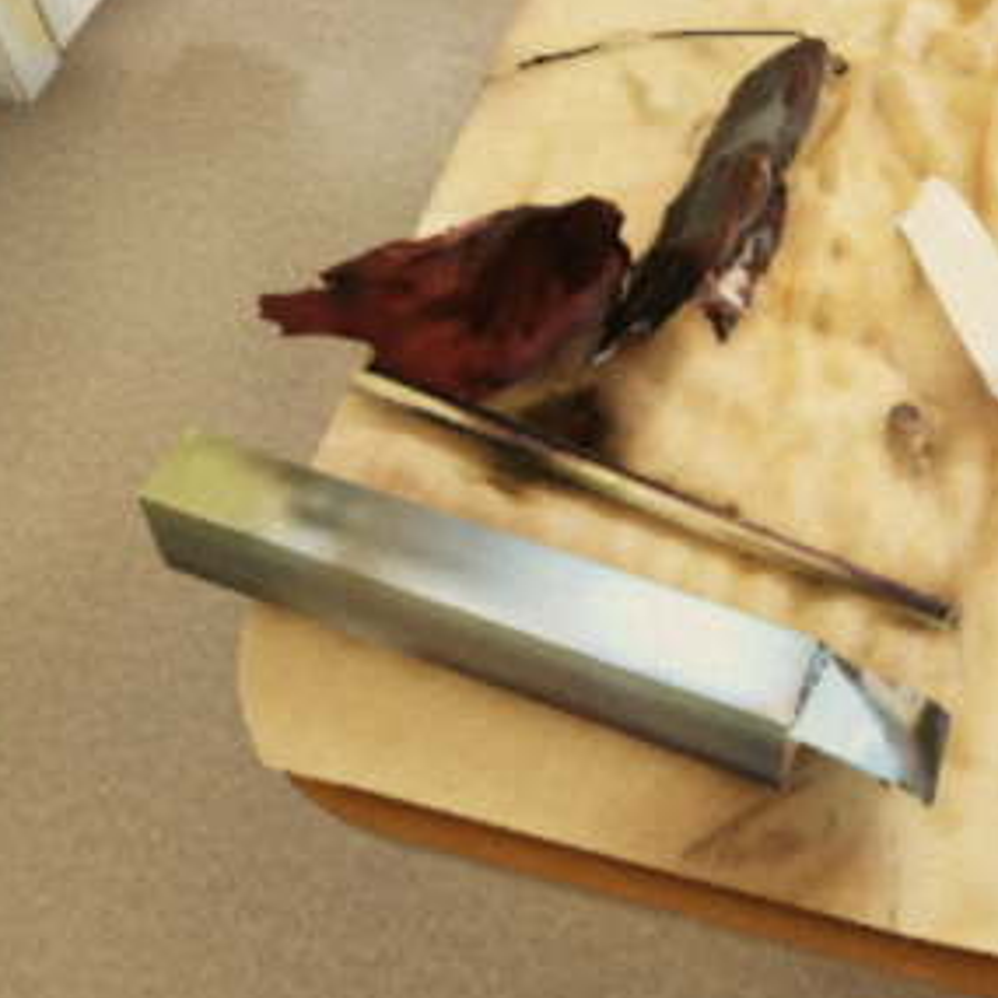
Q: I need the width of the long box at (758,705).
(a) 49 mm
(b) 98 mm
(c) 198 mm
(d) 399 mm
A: b
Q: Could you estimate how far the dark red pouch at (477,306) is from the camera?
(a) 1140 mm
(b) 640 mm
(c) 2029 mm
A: a
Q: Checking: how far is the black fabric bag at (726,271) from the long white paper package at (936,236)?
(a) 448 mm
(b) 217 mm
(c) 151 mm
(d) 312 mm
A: c
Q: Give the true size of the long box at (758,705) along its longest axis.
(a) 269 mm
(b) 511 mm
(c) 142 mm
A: b
